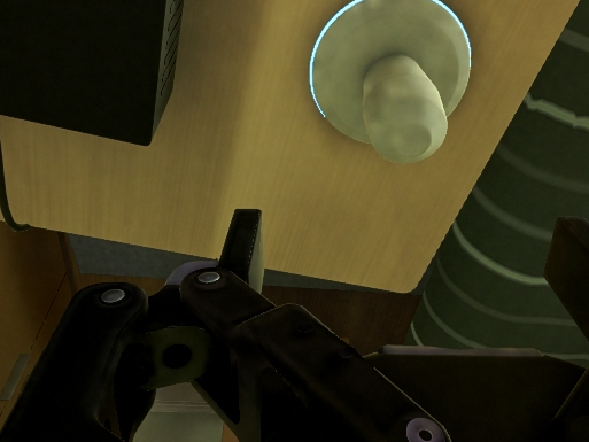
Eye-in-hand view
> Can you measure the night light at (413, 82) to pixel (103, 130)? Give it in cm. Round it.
21 cm
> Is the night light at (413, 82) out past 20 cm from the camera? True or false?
True
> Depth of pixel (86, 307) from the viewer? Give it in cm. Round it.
10 cm
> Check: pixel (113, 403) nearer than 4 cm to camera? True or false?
False
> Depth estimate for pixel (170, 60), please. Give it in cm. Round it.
39 cm
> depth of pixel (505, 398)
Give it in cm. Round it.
9 cm
